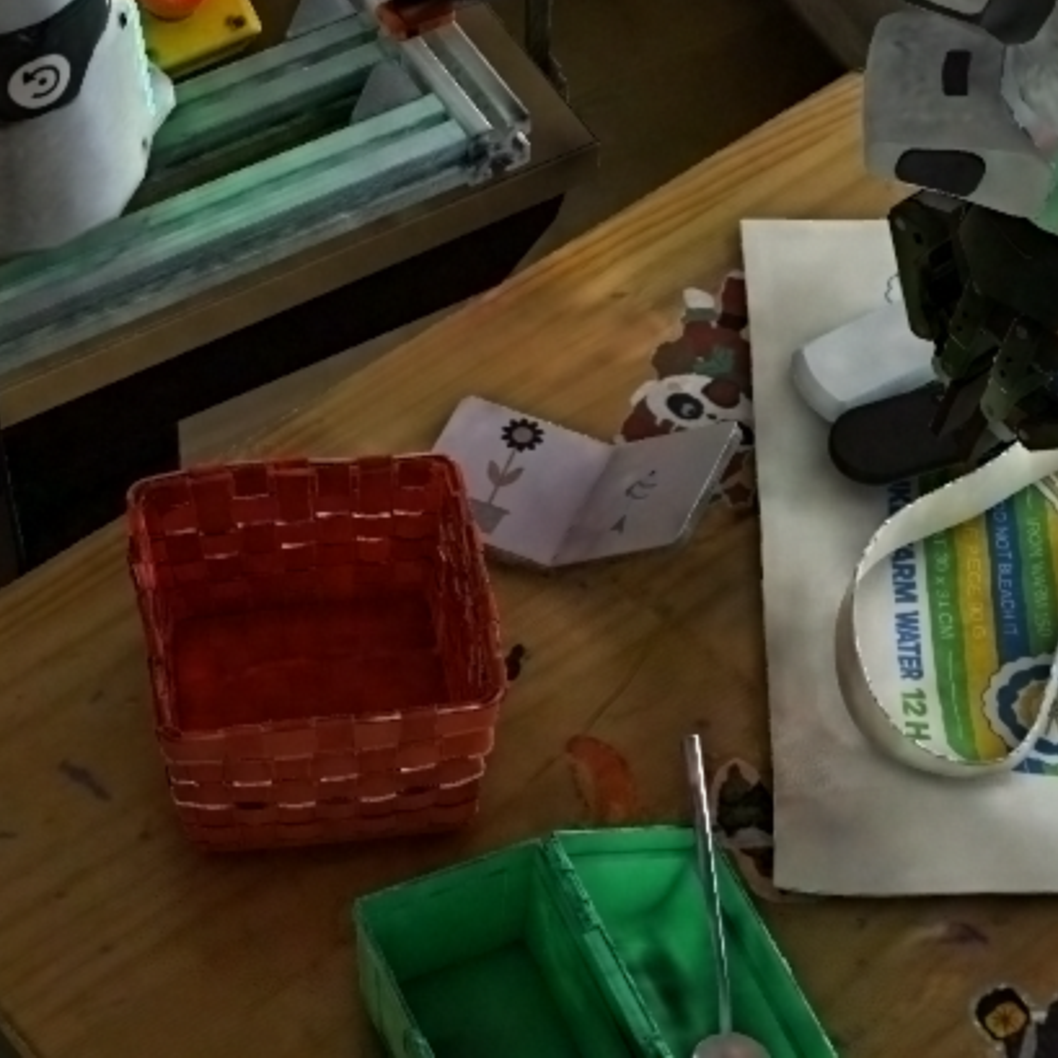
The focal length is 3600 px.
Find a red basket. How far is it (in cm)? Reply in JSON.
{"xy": [316, 658], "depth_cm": 145.8}
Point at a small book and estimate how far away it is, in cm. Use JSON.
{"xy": [632, 497], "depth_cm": 148.4}
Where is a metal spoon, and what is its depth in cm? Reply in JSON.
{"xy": [717, 1048], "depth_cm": 134.4}
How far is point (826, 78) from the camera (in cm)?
302.8
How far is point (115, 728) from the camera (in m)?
1.436
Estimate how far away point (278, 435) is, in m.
1.533
